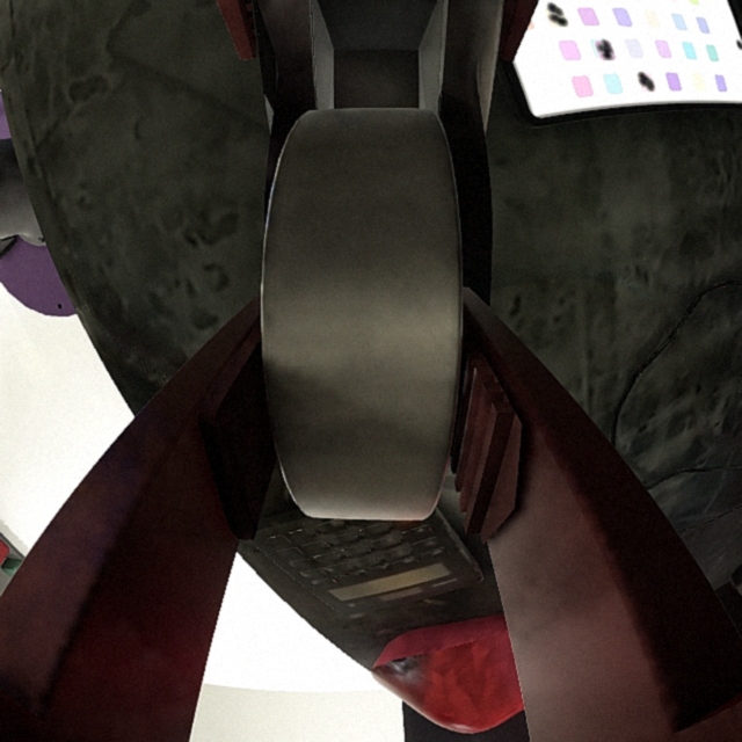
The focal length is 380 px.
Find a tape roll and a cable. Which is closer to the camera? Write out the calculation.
Tape roll: pixel (343, 217), depth ~ 4.6 cm
Cable: pixel (622, 401), depth ~ 19.0 cm
Compare the depths: 4.6 < 19.0
Answer: tape roll
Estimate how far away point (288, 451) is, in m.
0.054
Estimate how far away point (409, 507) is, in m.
0.064
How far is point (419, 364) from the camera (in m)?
0.047
